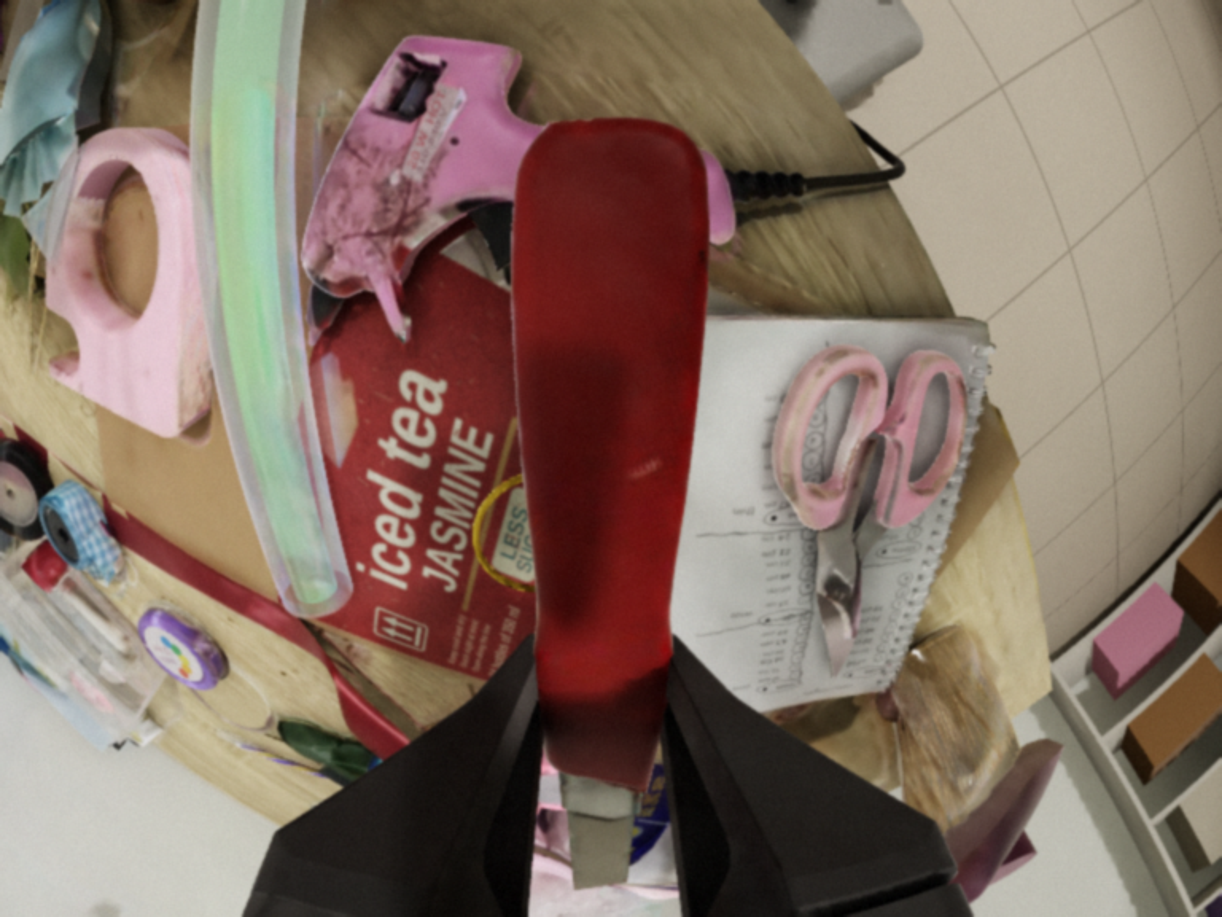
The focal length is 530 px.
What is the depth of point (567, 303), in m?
0.070
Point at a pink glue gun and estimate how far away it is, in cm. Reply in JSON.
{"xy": [443, 104], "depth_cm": 11.8}
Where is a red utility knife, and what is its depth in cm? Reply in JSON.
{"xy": [614, 465], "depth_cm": 7.9}
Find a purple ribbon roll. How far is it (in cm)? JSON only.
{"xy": [182, 658], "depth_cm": 24.1}
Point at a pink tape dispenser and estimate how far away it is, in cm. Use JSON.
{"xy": [163, 368], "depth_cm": 14.8}
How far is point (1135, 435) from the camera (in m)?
1.025
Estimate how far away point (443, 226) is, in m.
0.142
